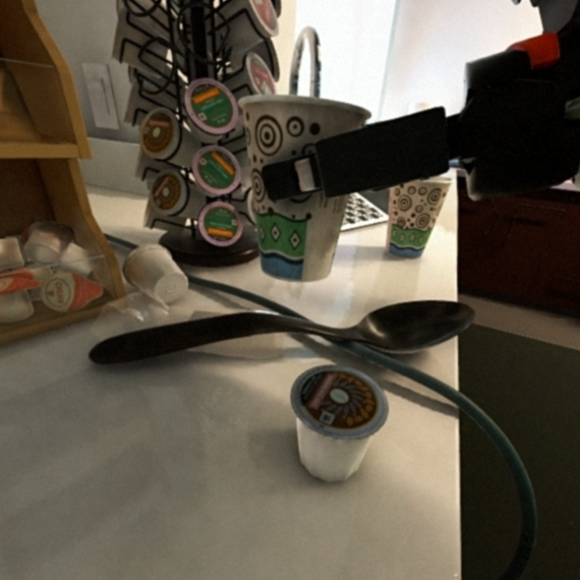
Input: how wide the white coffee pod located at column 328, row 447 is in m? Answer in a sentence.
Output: The width of the white coffee pod located at column 328, row 447 is 0.046 m.
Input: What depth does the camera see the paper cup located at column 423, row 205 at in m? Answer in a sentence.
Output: Looking through the camera, the paper cup located at column 423, row 205 is about 0.427 m away.
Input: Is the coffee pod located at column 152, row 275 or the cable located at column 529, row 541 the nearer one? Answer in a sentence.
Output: From the camera's viewpoint, the closer of the coffee pod located at column 152, row 275 and the cable located at column 529, row 541 is the cable.
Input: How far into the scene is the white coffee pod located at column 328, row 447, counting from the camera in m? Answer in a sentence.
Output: Seen from the camera, the white coffee pod located at column 328, row 447 lies at a depth of 0.148 m.
